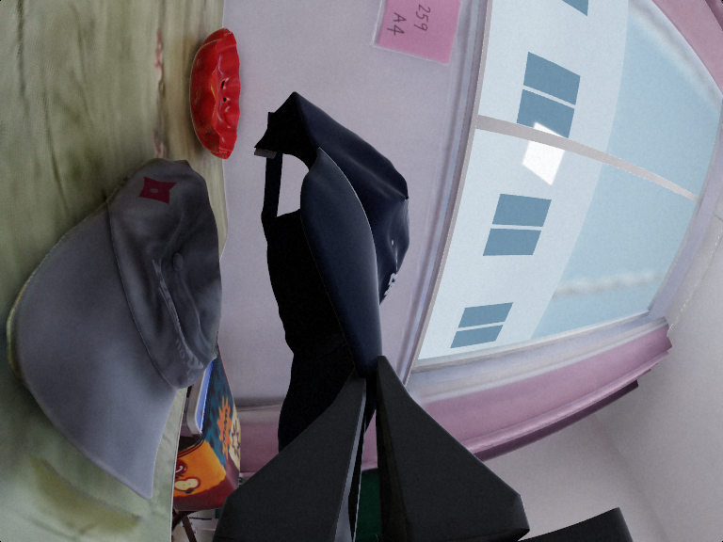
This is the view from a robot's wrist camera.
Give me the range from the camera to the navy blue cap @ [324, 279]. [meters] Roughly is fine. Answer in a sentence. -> The distance between the lens and the navy blue cap @ [324, 279] is 0.09 m.
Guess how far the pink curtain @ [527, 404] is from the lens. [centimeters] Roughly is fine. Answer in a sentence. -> The pink curtain @ [527, 404] is at a depth of 104 cm.
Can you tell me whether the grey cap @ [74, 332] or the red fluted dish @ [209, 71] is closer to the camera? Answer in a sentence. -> The nearer to the camera, of the grey cap @ [74, 332] and the red fluted dish @ [209, 71], is the grey cap.
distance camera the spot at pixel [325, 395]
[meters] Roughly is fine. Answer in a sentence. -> In camera coordinates, the spot at pixel [325, 395] has a depth of 0.16 m.
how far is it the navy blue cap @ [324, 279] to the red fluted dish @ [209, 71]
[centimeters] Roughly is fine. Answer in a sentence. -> Going straight from the navy blue cap @ [324, 279] to the red fluted dish @ [209, 71] covers 34 cm.
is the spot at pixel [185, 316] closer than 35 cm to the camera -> Yes.
